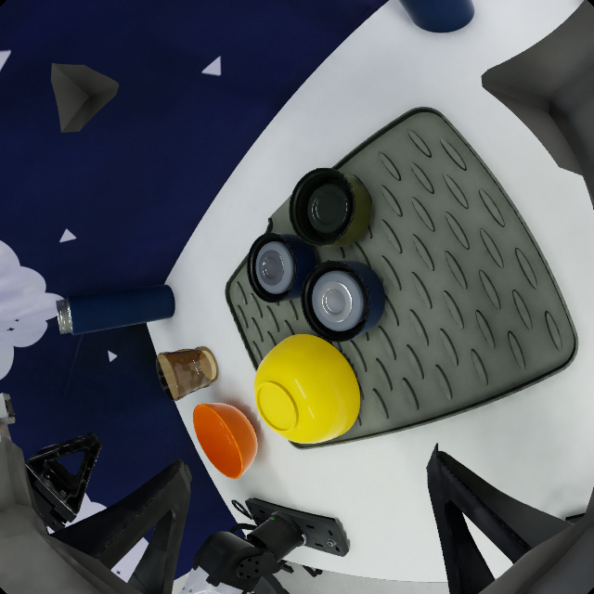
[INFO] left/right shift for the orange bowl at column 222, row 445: Left: 12.8 centimetres.
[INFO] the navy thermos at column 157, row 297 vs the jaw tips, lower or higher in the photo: Higher.
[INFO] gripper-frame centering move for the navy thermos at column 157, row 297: Left: 25.7 centimetres; down: 5.4 centimetres.
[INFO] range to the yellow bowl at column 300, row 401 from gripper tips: 14.6 centimetres.
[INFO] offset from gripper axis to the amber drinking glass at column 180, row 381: Left: 16.8 centimetres; down: 13.0 centimetres.
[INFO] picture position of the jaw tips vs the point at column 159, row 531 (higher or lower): Higher.
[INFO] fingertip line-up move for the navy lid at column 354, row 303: Right: 3.5 centimetres; up: 1.8 centimetres.
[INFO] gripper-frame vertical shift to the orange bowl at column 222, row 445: Down: 25.6 centimetres.
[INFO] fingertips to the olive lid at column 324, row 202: 20.2 centimetres.
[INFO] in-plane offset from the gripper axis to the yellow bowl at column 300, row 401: Left: 0.5 centimetres; down: 6.8 centimetres.
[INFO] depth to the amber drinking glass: 35.4 centimetres.
